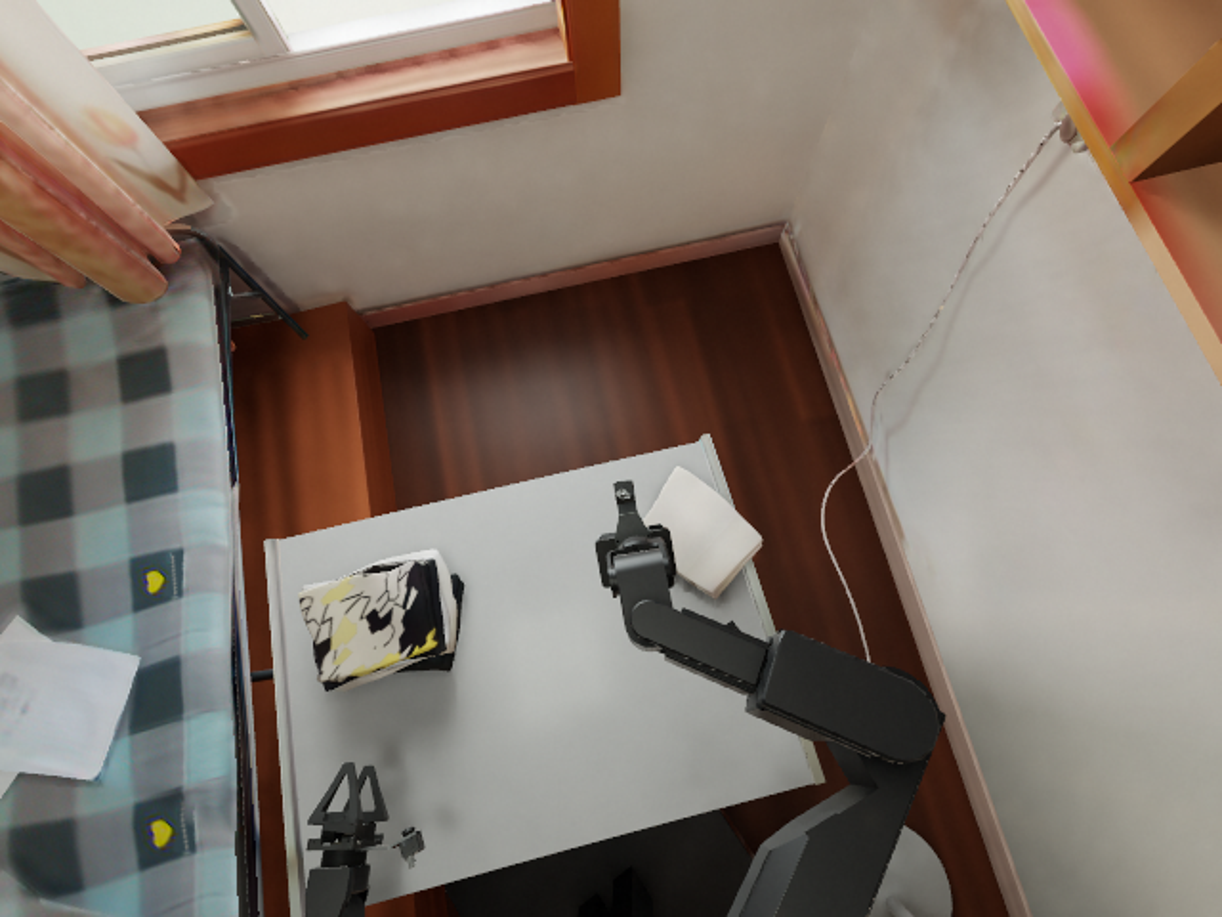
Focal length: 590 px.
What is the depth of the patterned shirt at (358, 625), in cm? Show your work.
Real span ≈ 18.8 cm
Opposite edges: (313, 639), (431, 605)
Span in pixels = √((431 − 313)² + (639 − 605)²) = 123 px
Distance = focal length × real span ÷ span in pixels = 590 × 18.8 ÷ 123 = 90.2 cm
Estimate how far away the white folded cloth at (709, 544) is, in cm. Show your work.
Real span ≈ 18.7 cm
Opposite edges: (657, 498), (740, 571)
Span in pixels = √((740 − 657)² + (571 − 498)²) = 111 px
Distance = focal length × real span ÷ span in pixels = 590 × 18.7 ÷ 111 = 99.4 cm
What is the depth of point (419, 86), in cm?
119.7
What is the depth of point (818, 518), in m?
1.78
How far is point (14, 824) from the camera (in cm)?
103.5
